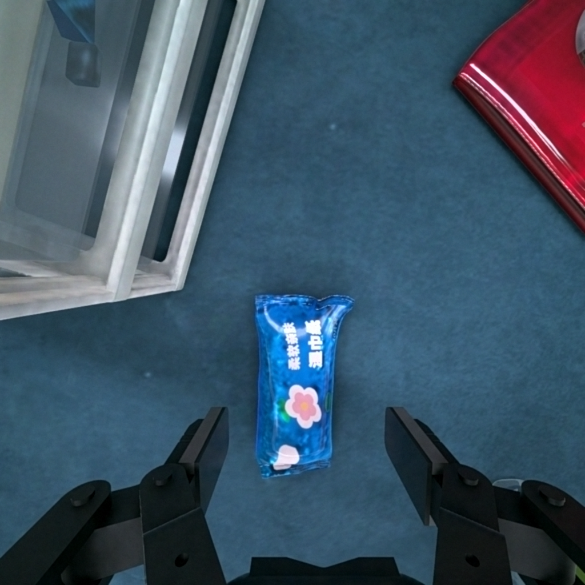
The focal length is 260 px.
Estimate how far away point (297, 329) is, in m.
0.162
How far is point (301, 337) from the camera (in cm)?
16.2
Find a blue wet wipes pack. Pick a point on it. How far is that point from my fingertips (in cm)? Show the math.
Where the fingertips would meet: pixel (306, 423), depth ≈ 12.3 cm
Blue wet wipes pack: pixel (296, 319), depth ≈ 16.4 cm
Ahead = object depth - fingertip depth = 16.4 - 12.3 = 4.1 cm
Right of the fingertips ≈ -0.4 cm
Down from the fingertips ≈ -4.5 cm
Straight-line distance = √(ahead² + right² + down²) = √(4.1² + (-0.4)² + (-4.5)²) = 6.1 cm
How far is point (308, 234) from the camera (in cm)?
18.6
